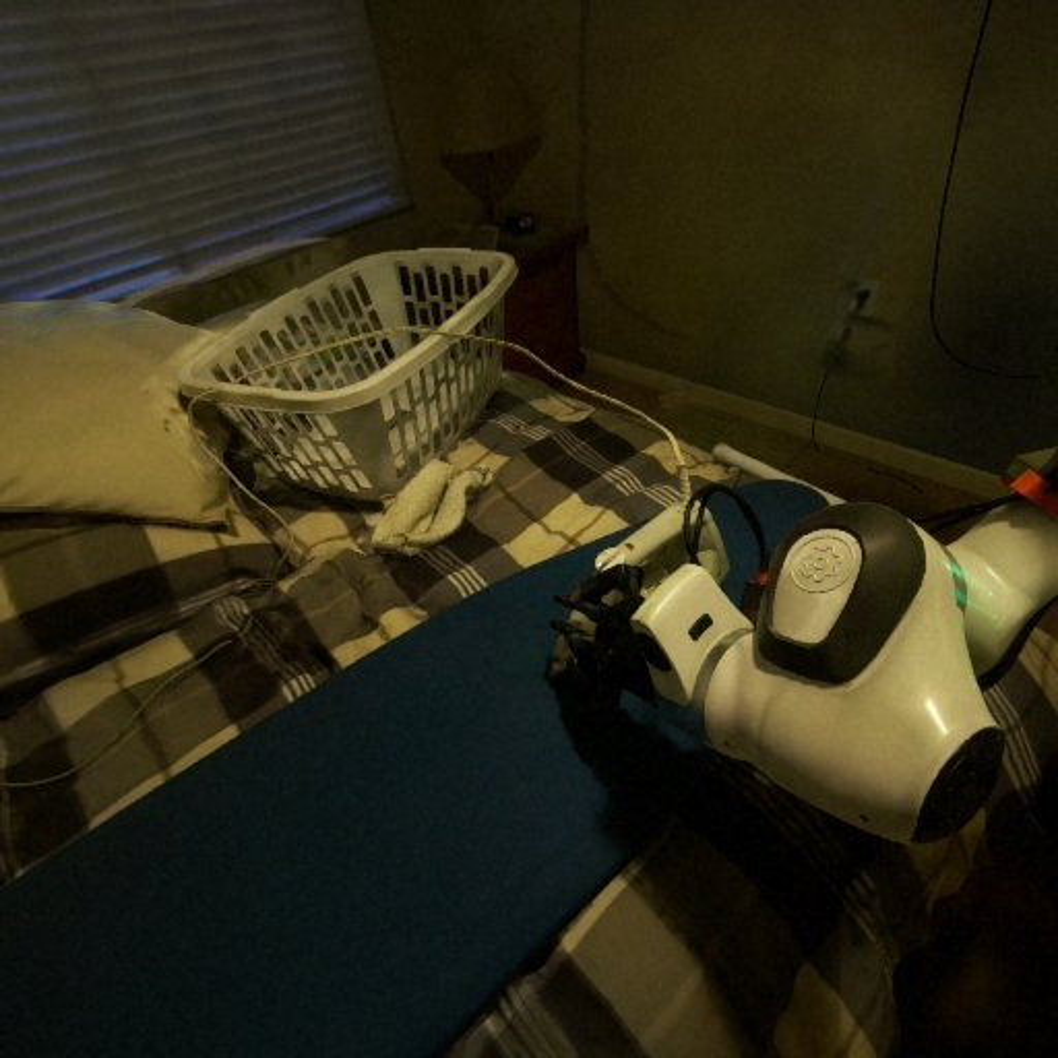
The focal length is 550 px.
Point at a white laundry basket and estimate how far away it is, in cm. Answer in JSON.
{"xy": [360, 441], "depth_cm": 83.8}
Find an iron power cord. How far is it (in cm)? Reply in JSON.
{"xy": [685, 496], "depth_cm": 61.1}
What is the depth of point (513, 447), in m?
1.002
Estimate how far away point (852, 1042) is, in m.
0.479
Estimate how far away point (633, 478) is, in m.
0.897
